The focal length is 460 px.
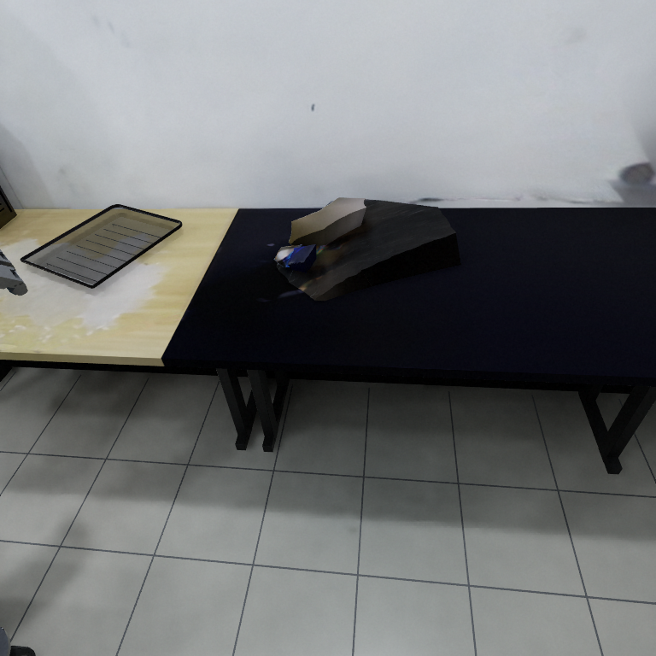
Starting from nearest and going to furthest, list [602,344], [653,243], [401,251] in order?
[602,344]
[401,251]
[653,243]

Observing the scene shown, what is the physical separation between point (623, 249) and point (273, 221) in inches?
34.43

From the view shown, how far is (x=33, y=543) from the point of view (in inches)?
55.51

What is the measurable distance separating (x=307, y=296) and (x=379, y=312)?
16.8 centimetres

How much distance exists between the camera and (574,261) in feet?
3.484

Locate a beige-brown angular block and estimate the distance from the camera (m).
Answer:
[335,222], 1.054 m

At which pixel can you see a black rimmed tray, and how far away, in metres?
(109, 247), 1.222 metres

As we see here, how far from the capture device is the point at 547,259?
1076 mm

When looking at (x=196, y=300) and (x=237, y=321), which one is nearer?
(x=237, y=321)

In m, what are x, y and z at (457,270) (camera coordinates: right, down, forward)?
(0.298, -0.133, 1.066)

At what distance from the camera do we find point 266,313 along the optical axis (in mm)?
993

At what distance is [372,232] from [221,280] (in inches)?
14.67

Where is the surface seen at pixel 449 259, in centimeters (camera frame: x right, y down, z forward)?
(27.9, -15.8, 106.1)

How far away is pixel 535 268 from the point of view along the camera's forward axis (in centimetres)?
105.2

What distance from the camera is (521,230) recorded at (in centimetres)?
117.5

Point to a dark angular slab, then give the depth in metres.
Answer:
(424, 234), 1.035 metres

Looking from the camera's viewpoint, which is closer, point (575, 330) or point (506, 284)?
point (575, 330)

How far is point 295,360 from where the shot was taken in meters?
0.886

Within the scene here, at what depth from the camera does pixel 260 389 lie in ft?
4.695

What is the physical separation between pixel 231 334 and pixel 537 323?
2.026ft
